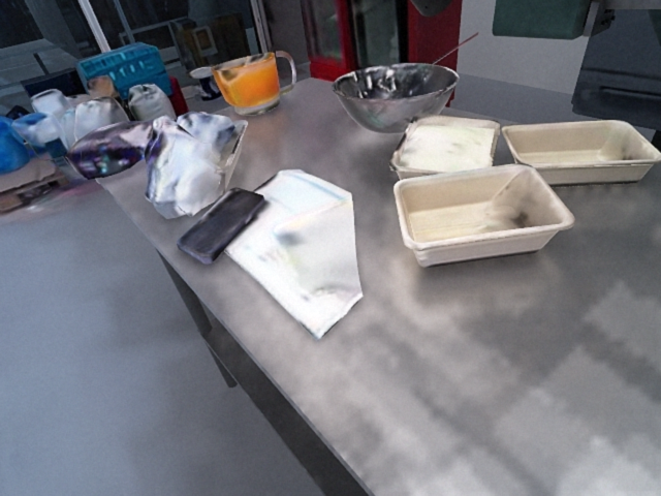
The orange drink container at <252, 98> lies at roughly 0.858 m from the camera.
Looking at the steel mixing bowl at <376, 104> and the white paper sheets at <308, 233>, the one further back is the steel mixing bowl.
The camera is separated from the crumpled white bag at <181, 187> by 0.555 m.
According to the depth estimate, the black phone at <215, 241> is 0.496 m from the camera.
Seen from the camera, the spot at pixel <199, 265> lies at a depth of 0.484 m.
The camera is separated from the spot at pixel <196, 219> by 0.568 m.
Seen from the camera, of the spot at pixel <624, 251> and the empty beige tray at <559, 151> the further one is the empty beige tray at <559, 151>.
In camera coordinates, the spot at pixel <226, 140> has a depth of 0.633 m.
